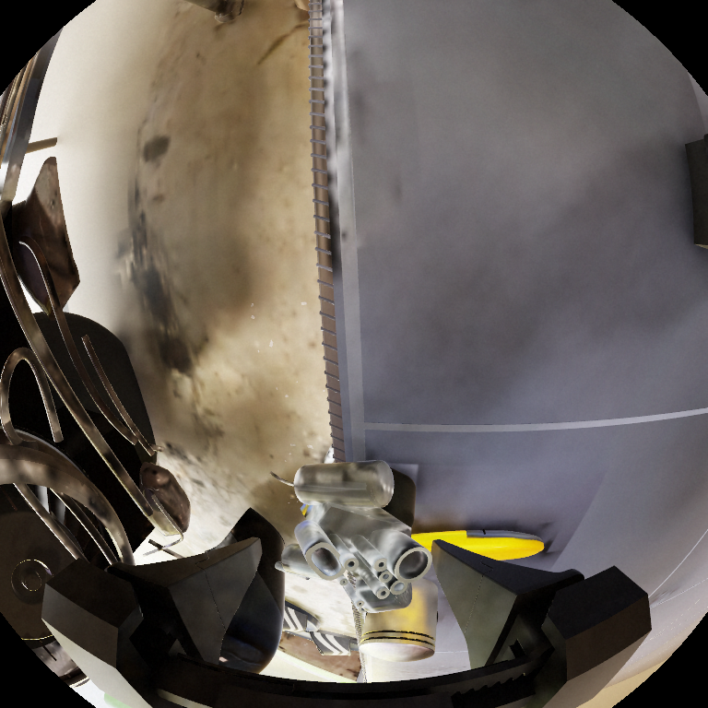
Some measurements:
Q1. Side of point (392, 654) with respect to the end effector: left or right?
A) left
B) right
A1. B)

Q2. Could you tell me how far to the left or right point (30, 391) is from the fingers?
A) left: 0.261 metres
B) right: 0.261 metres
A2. A)

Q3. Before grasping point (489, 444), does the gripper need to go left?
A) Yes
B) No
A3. B)

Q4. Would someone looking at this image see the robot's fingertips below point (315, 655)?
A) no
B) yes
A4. A)

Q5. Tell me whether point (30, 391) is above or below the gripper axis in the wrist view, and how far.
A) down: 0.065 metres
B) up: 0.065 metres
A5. B)

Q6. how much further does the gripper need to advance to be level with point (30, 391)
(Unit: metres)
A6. 0.017 metres

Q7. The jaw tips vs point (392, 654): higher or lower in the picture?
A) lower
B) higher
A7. B)

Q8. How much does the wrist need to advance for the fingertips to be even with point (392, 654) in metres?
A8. 0.008 metres

